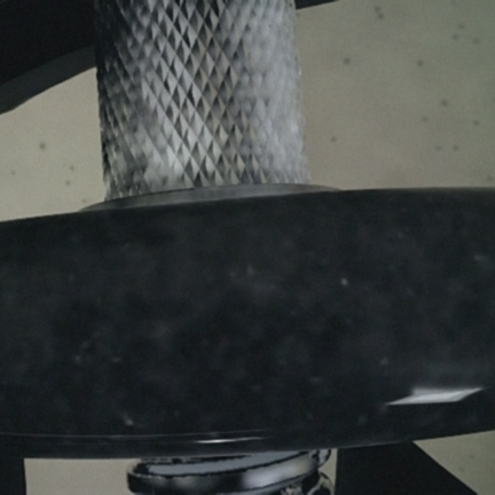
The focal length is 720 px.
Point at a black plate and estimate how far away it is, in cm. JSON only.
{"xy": [14, 313], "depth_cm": 4.5}
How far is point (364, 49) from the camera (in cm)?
19.8
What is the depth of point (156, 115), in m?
0.078
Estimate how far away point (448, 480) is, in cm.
9.3
